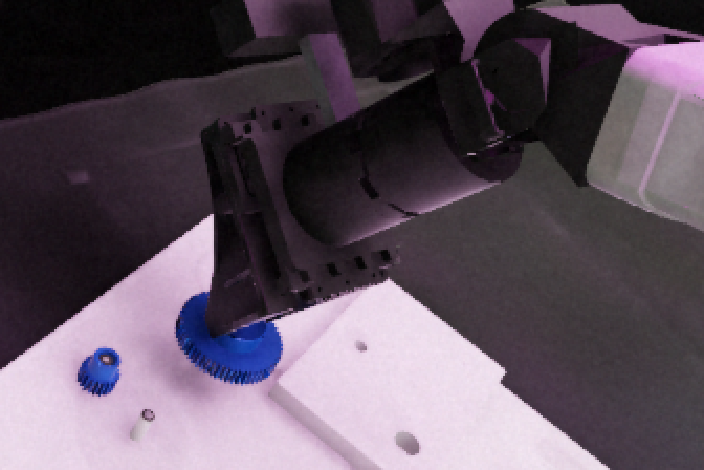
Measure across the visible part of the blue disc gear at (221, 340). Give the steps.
True size ≈ 6.1 cm
Edge pixels: (176, 319), (276, 365)
Size in the image = √((276 − 176)² + (365 − 319)²) = 110 px
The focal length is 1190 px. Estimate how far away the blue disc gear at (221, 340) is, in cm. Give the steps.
Distance = focal length × true size / size in the image = 1190 × 6.1 / 110 = 66.0 cm
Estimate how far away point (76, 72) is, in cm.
166.7
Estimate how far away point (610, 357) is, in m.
0.891
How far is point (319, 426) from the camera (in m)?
0.693
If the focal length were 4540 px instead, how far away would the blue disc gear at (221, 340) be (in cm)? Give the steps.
Distance = focal length × true size / size in the image = 4540 × 6.1 / 110 = 251.8 cm
